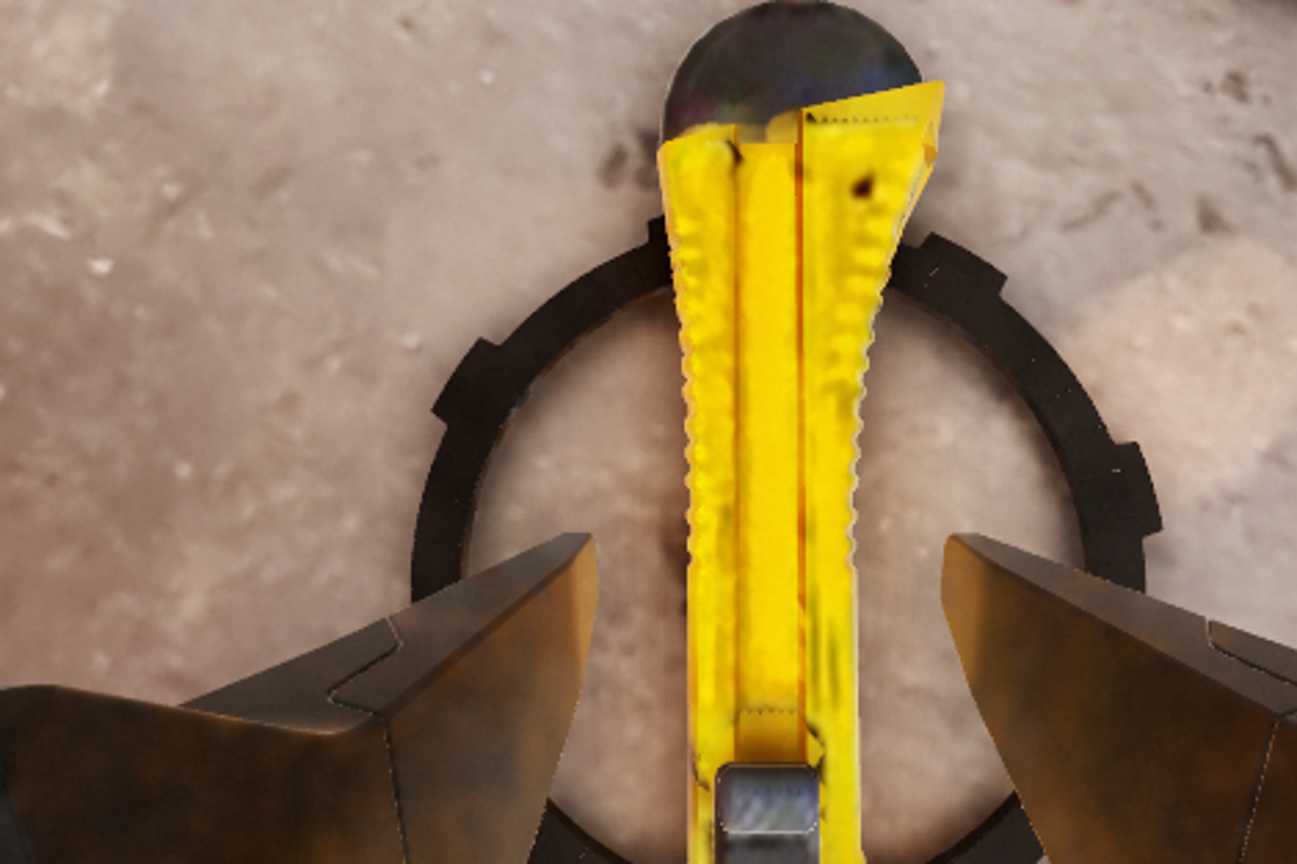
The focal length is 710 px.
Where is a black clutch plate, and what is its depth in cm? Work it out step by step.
Position in the image: (972, 313)
Edge pixels: (920, 245), (1144, 554)
Apparent size = √((1144 - 920)² + (554 - 245)²) = 382 px
Physical size ≈ 6.0 cm
Depth = focal length × physical size / apparent size = 710 × 6.0 / 382 = 11.2 cm
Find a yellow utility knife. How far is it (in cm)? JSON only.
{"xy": [787, 117], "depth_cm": 10.4}
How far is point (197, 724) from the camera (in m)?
0.03
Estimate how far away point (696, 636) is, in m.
0.10
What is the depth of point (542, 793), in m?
0.07
